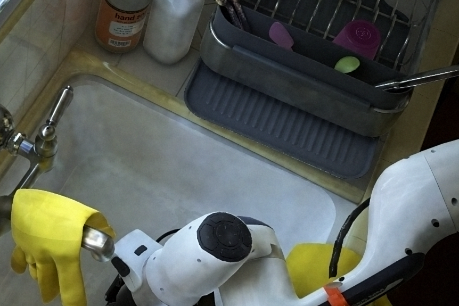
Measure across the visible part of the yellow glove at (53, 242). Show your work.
Physical size ≈ 11.0 cm
Edges: (38, 281), (71, 199)
Size in pixels = √((71 − 38)² + (281 − 199)²) = 88 px
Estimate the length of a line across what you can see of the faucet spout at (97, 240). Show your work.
Physical size ≈ 3.1 cm
Edges: (91, 255), (102, 231)
Size in pixels = √((102 − 91)² + (255 − 231)²) = 26 px
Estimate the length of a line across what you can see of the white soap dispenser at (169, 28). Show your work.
Physical size ≈ 7.5 cm
Edges: (147, 23), (193, 34)
Size in pixels = √((193 − 147)² + (34 − 23)²) = 47 px
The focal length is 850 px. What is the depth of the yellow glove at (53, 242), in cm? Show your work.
Distance from the camera = focal length × physical size / size in pixels = 850 × 11.0 / 88 = 106.2 cm
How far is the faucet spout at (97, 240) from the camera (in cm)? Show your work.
Distance from the camera = focal length × physical size / size in pixels = 850 × 3.1 / 26 = 101.3 cm
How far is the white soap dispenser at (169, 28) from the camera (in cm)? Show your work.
Distance from the camera = focal length × physical size / size in pixels = 850 × 7.5 / 47 = 135.6 cm
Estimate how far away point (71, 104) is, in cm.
136.2
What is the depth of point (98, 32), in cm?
134.8
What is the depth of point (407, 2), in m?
1.523
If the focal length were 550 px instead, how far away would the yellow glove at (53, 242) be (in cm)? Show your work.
Distance from the camera = focal length × physical size / size in pixels = 550 × 11.0 / 88 = 68.8 cm
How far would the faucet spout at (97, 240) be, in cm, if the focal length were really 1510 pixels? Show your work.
Distance from the camera = focal length × physical size / size in pixels = 1510 × 3.1 / 26 = 180.0 cm
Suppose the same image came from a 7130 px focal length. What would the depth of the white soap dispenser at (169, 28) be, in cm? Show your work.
Distance from the camera = focal length × physical size / size in pixels = 7130 × 7.5 / 47 = 1137.8 cm
